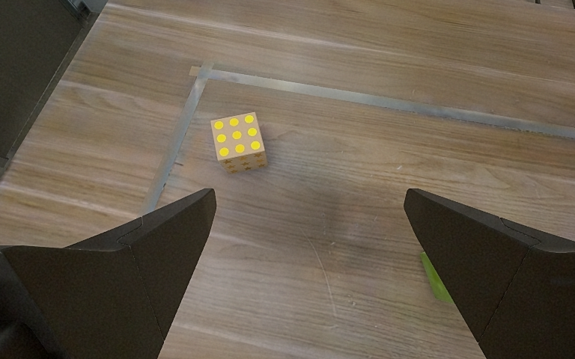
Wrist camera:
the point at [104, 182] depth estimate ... 33.0 cm
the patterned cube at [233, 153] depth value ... 28.2 cm
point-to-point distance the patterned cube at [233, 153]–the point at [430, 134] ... 28.8 cm
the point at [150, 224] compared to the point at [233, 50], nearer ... the point at [150, 224]
